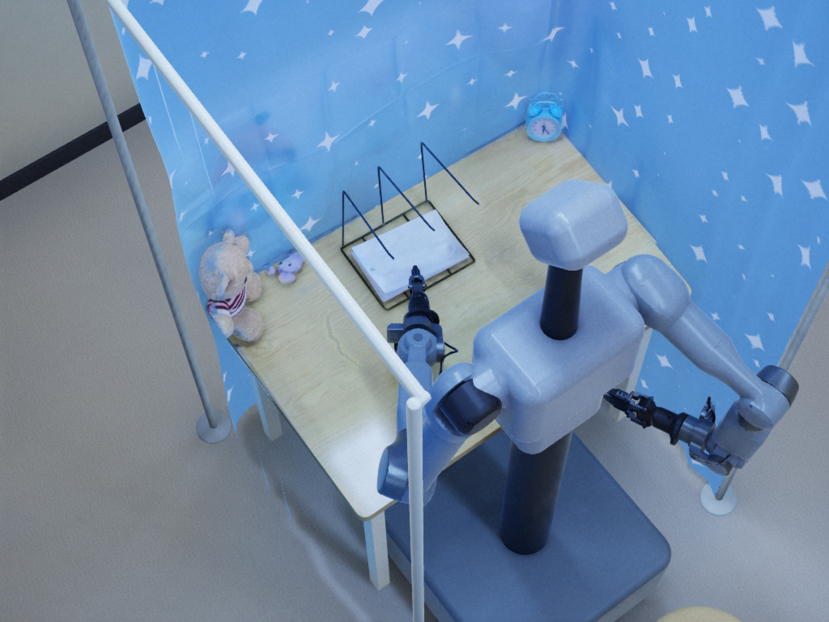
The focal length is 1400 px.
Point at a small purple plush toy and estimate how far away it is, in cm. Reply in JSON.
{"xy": [294, 259], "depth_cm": 340.8}
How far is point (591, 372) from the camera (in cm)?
262.2
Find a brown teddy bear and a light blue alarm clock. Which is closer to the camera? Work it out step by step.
Brown teddy bear: pixel (223, 274), depth ≈ 310.0 cm
Light blue alarm clock: pixel (545, 123), depth ≈ 356.1 cm
Depths: 310.0 < 356.1
Closer to the camera: brown teddy bear
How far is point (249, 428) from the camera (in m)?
4.033
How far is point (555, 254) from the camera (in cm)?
237.3
